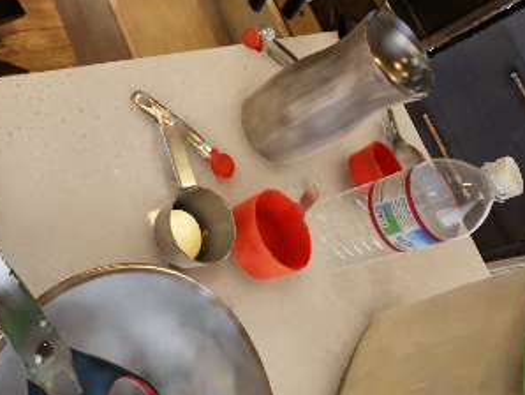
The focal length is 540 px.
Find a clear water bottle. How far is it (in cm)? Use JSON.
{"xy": [399, 217], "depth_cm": 41.1}
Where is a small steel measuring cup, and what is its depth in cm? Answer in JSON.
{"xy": [178, 237], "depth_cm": 43.6}
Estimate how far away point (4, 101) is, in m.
0.40
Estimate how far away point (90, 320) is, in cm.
34.6
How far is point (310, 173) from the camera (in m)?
0.56
